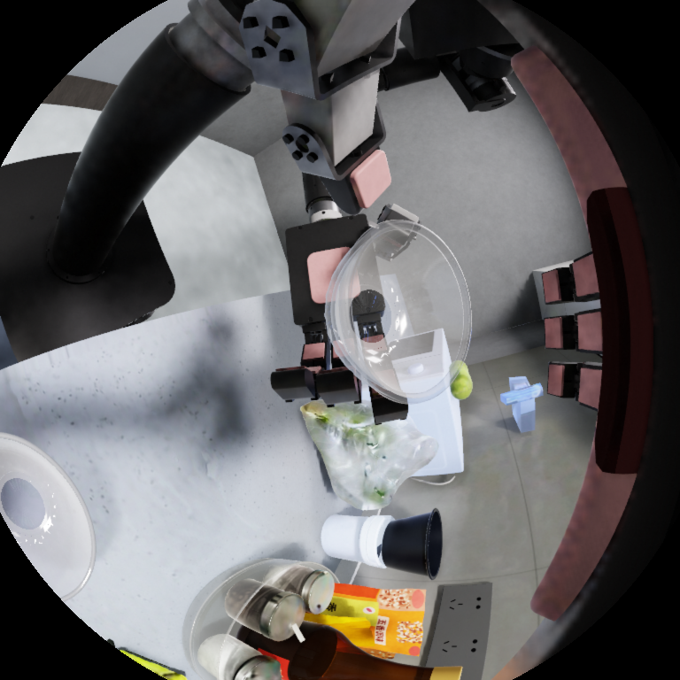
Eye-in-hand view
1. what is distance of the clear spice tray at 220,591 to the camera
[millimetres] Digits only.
179
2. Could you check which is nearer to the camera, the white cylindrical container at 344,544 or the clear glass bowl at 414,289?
clear glass bowl
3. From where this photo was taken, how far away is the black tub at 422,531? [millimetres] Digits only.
344
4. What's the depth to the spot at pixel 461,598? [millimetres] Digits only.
258
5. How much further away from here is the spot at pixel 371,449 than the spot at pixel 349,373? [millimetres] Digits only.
243
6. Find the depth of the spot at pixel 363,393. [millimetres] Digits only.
608
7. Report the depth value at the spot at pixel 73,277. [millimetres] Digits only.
382
